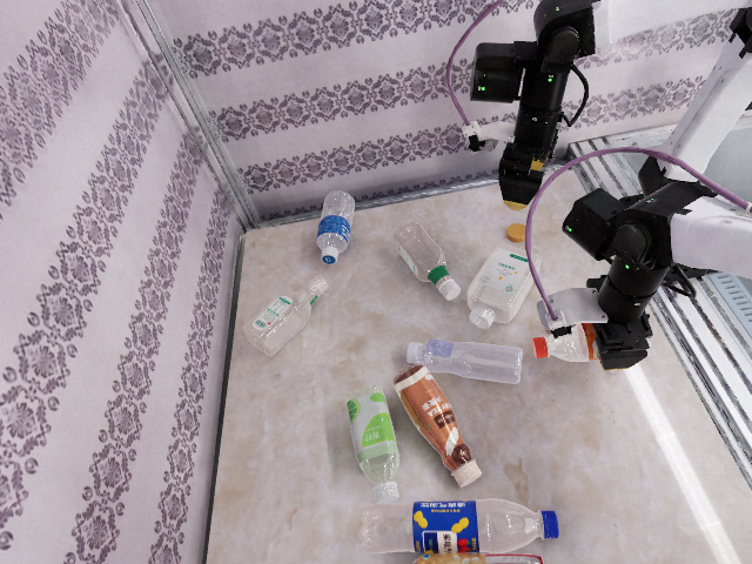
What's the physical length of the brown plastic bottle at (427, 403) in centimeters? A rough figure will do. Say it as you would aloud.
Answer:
sixteen centimetres
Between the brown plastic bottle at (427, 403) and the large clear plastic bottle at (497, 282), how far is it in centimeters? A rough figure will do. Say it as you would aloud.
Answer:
twenty-four centimetres
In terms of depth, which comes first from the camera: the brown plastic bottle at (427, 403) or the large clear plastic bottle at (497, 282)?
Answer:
the brown plastic bottle
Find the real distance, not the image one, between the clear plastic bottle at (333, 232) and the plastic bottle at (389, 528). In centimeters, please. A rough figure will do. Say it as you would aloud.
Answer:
fifty-two centimetres
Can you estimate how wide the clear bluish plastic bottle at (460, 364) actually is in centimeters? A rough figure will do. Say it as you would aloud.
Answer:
five centimetres
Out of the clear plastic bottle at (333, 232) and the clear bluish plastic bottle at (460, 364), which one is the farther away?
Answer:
the clear plastic bottle
